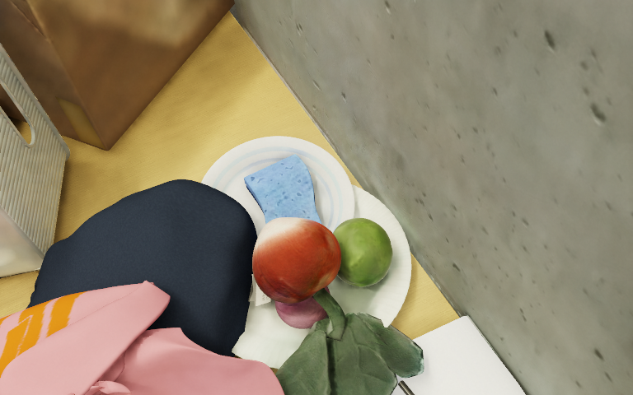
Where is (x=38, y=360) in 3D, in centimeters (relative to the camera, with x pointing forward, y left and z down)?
(43.0, 19.4, 11.4)

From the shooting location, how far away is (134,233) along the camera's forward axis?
0.582m

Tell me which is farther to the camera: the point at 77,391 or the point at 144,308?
the point at 144,308

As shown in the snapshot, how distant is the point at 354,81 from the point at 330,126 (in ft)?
0.460

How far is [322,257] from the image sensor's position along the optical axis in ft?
1.764

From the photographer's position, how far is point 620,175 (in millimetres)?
308

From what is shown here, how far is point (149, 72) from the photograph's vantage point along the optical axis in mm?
798

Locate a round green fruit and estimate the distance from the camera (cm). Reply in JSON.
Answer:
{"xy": [357, 259], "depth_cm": 57.9}

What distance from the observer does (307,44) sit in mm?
670

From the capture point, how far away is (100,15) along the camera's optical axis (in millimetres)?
685

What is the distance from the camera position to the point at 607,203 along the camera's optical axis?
32.7 cm

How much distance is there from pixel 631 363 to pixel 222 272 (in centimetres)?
34.6

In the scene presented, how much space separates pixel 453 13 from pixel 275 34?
421mm

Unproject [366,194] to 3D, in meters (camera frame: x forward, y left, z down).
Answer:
(0.672, -0.054, -0.003)

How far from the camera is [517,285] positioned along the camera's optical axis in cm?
46.2

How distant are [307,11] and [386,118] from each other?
0.510 ft

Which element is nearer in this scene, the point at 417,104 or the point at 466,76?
the point at 466,76

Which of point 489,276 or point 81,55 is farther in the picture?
point 81,55
